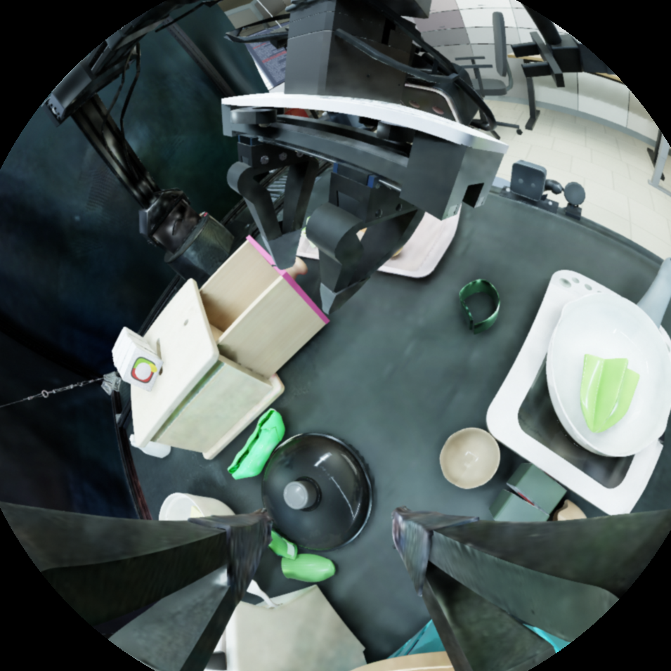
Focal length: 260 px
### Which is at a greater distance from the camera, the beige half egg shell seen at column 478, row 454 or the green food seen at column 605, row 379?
the beige half egg shell

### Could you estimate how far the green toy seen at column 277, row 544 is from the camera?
20.2 cm

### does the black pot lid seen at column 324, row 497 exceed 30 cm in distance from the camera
no

